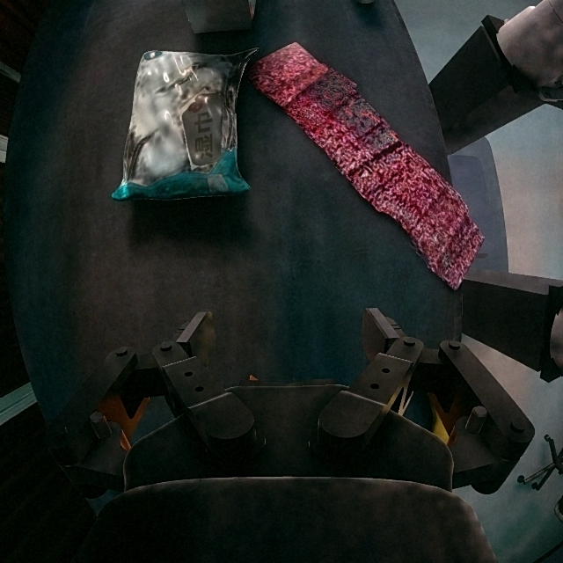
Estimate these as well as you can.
(1) Estimate the camera's range to point <414, 19>.
[A] 0.638m [B] 1.792m [C] 0.901m [D] 1.271m
Solution: C
(2) Can you tell me whether point <469, 427> or the pink mottled strip at <456, 260> is closer to the camera?
[A] the pink mottled strip at <456, 260> [B] point <469, 427>
Solution: B
(3) How far back from the lens is point <105, 292>?
[A] 0.332m [B] 0.647m
Solution: A
(4) Can you tell how far point <320, 225> is from the camera?
[A] 0.318m [B] 0.690m
Solution: A
(5) Point <521, 269> nearer to the lens than point <449, 118>?
[A] Yes [B] No
Solution: B
(6) Say the depth of point <298, 60>.
[A] 1.097m [B] 0.563m [C] 0.289m
Solution: C
(7) distance the pink mottled strip at <456, 260> and point <298, 60>
[A] 0.331m [B] 1.293m [C] 0.654m
Solution: A
